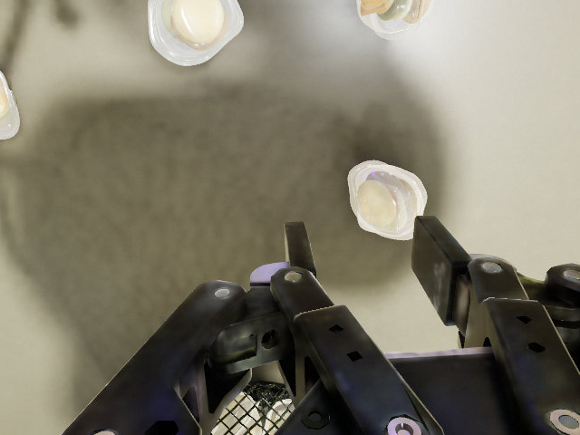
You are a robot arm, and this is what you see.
Measured from the camera, the black wire mesh basket near (262, 384) is 30.1 cm away.
In this image, the point at (499, 37) is behind the point at (423, 368) by roughly 15.5 cm.
From the viewpoint of this photo, the point at (278, 389) is 30.9 cm away.
Of the clear plastic food package near (392, 216) and the point at (521, 336), the one with the larger depth is the clear plastic food package near (392, 216).
The estimated depth of the point at (492, 56) from the camera is 25.1 cm.
The distance from the camera to the point at (469, 27) is 24.6 cm.
The camera sees the point at (393, 86) at a depth of 25.4 cm.
